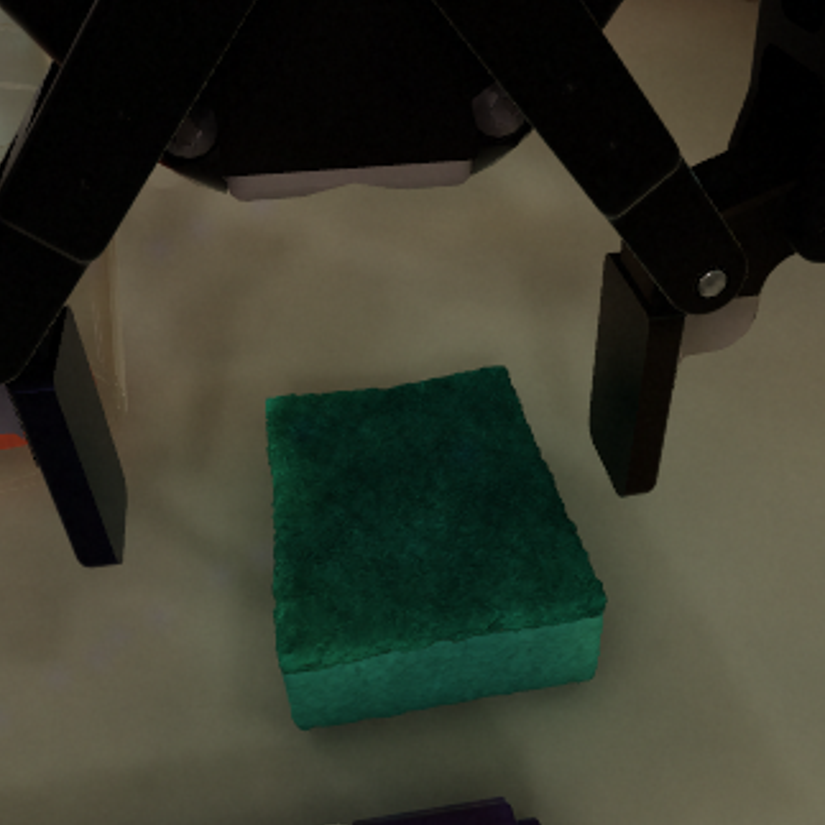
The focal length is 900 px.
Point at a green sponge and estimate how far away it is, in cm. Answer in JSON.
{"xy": [422, 512], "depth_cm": 17.6}
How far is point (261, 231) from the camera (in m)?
0.310
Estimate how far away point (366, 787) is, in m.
0.158
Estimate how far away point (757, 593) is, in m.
0.191
